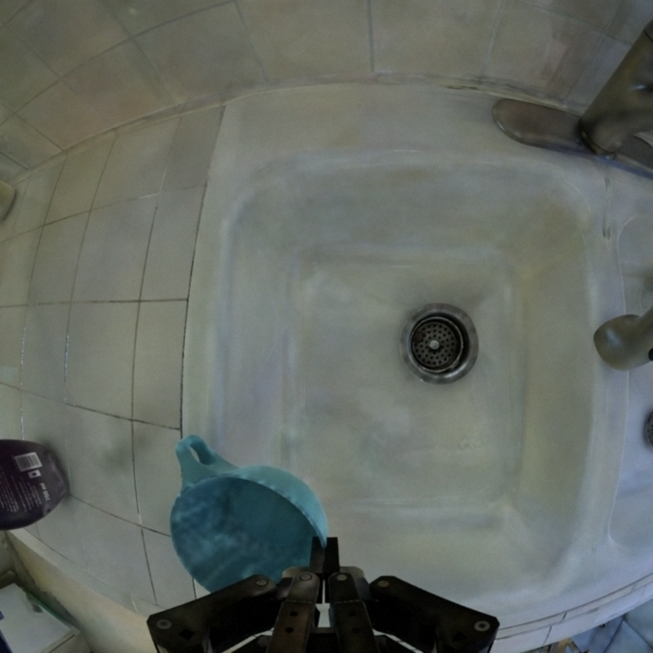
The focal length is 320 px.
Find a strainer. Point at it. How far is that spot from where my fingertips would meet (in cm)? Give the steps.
Where the fingertips would meet: at (323, 551), depth ≈ 15.3 cm
Strainer: at (437, 347), depth ≈ 46.5 cm
Forward = object depth − fingertip depth = 46.5 − 15.3 = 31.2 cm
Right of the fingertips ≈ 17.0 cm
Down from the fingertips ≈ -9.8 cm
Distance = √(forward² + right² + down²) = √(31.2² + 17.0² + (-9.8)²) = 36.9 cm
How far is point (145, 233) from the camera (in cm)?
27.8
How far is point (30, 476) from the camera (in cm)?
21.2
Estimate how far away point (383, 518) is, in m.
0.385
